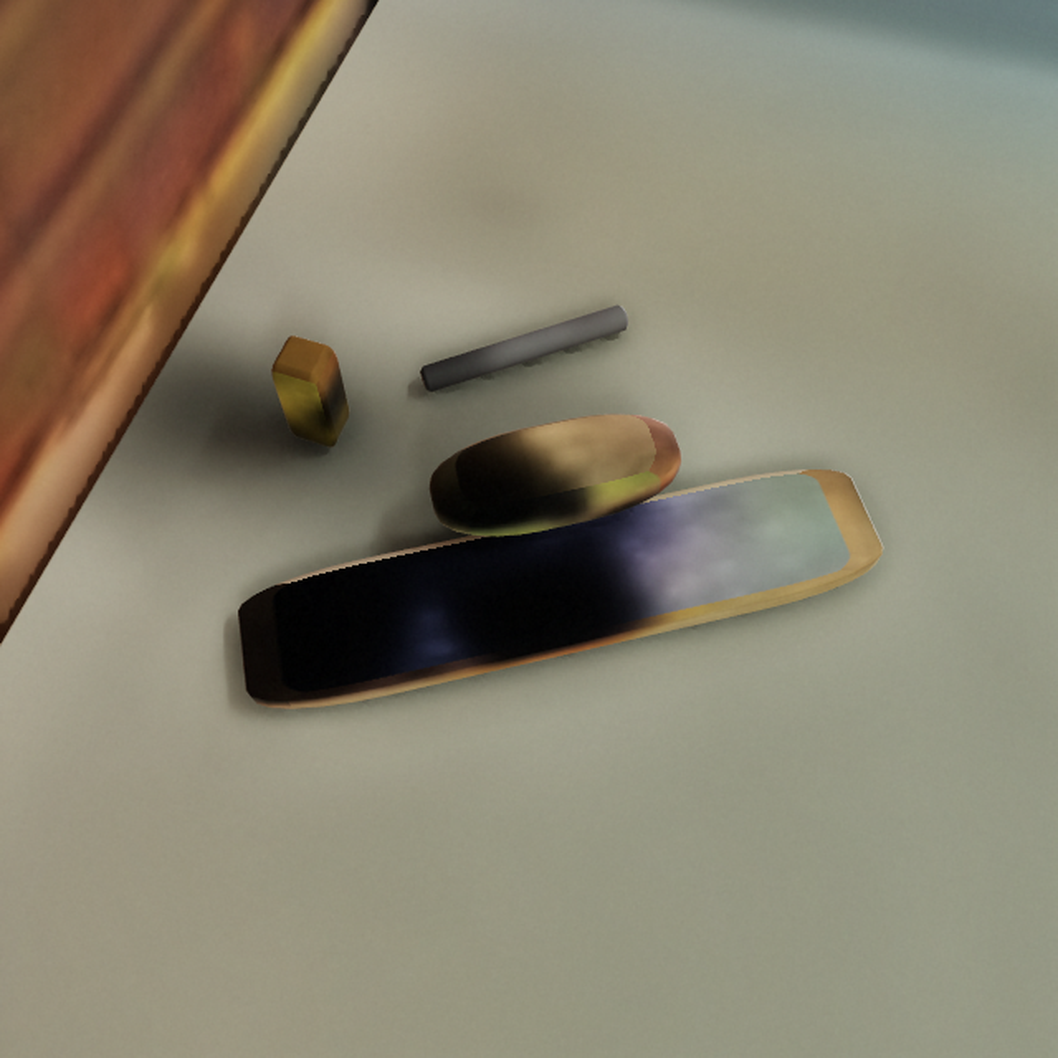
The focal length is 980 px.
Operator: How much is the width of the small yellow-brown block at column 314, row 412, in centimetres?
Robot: 2.1 centimetres
